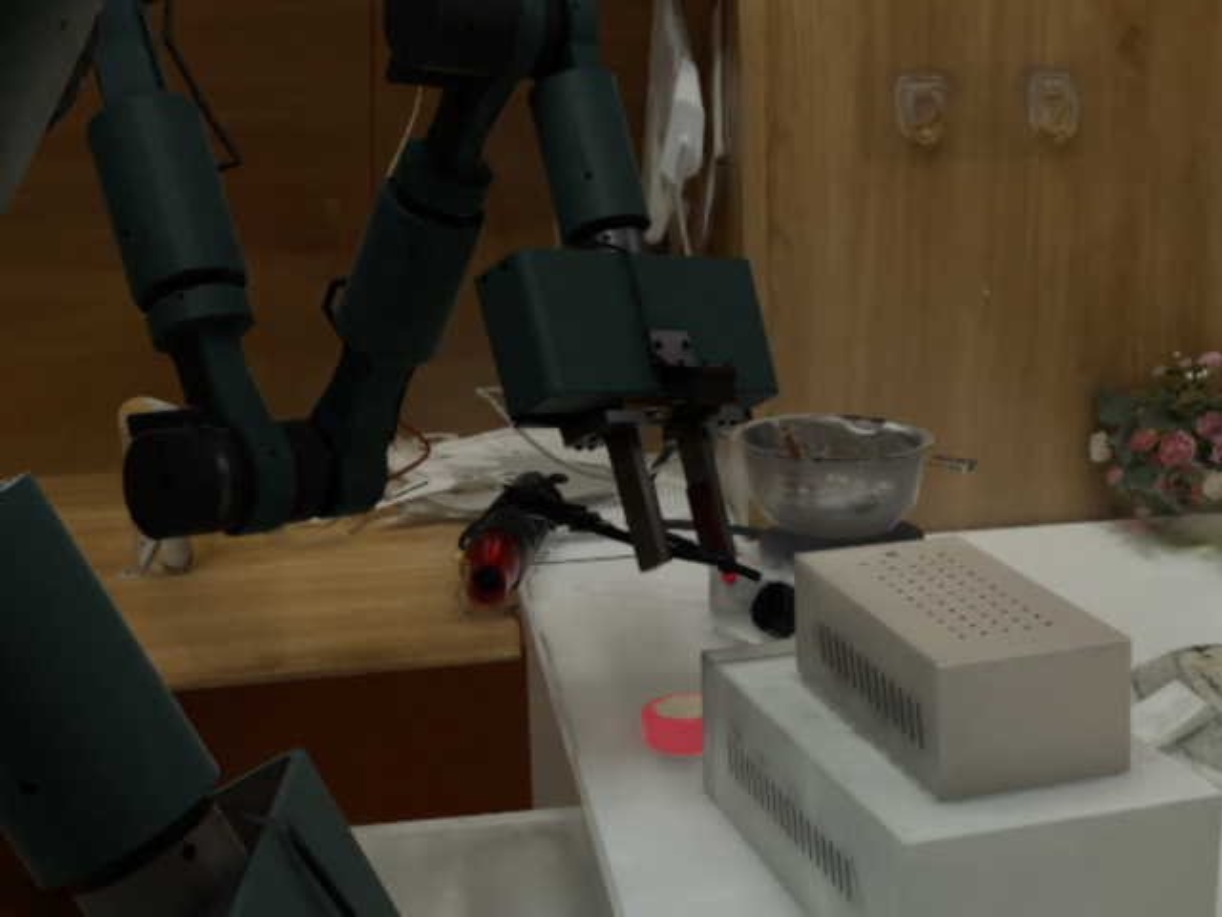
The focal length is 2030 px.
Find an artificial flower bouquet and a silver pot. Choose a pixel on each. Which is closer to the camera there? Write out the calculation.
Artificial flower bouquet: pixel (1177, 461), depth: about 137.8 cm
Silver pot: pixel (806, 499), depth: about 120.9 cm
Depths: 120.9 < 137.8
Answer: silver pot
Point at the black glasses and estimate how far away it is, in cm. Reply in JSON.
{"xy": [554, 511], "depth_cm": 101.4}
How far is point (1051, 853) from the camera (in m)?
0.794
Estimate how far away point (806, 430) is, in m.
1.304
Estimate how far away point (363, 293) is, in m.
1.090
